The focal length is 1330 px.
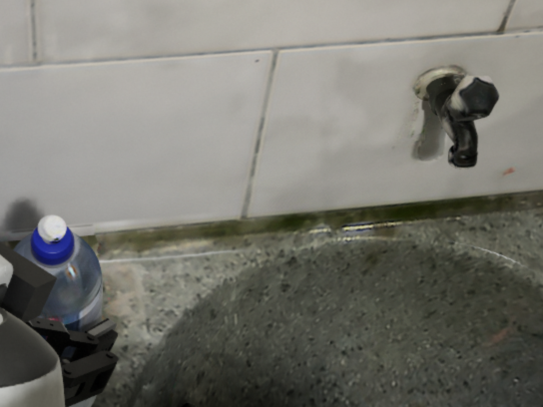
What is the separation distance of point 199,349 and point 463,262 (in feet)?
0.776

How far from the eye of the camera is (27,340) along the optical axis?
59.9 centimetres

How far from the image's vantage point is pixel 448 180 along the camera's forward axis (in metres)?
1.086

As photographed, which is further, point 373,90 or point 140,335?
point 140,335

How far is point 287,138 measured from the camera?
992 millimetres

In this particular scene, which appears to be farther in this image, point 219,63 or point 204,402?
point 204,402

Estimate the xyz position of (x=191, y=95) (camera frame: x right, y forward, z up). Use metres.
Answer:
(-0.056, 0.926, 0.075)

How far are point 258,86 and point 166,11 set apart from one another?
11.0cm

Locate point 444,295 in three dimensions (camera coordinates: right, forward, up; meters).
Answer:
(0.151, 1.165, -0.081)

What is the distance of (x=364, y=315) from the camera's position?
3.880 ft

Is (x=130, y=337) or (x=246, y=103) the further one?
(x=130, y=337)

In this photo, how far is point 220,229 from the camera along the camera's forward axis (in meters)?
1.078

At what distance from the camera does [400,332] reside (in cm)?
119.6

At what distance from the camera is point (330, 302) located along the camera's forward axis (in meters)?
1.163

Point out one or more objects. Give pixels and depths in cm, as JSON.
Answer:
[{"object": "black wall tap", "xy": [433, 82], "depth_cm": 96.3}]

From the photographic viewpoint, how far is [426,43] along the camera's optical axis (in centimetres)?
92.7

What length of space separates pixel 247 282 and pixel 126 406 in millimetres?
154

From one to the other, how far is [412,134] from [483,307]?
0.217 m
